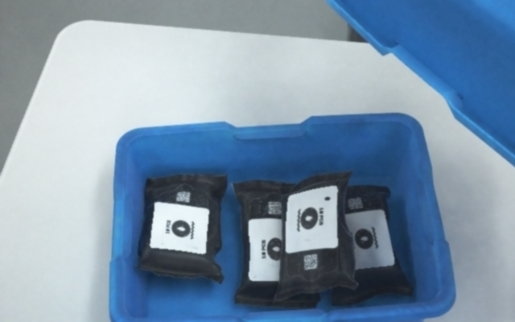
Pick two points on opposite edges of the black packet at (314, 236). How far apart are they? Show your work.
Actual size ≈ 6.8 cm
Endpoints: (281, 238), (350, 234)
Size in the image = √((350 − 281)² + (238 − 234)²) = 69 px
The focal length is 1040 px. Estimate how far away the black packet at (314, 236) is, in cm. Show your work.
Distance = focal length × actual size / size in the image = 1040 × 6.8 / 69 = 102.5 cm
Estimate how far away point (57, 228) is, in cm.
110.5
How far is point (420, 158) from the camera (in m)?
1.048
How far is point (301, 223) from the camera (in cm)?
101.6
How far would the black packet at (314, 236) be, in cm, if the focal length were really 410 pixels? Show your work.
Distance = focal length × actual size / size in the image = 410 × 6.8 / 69 = 40.4 cm
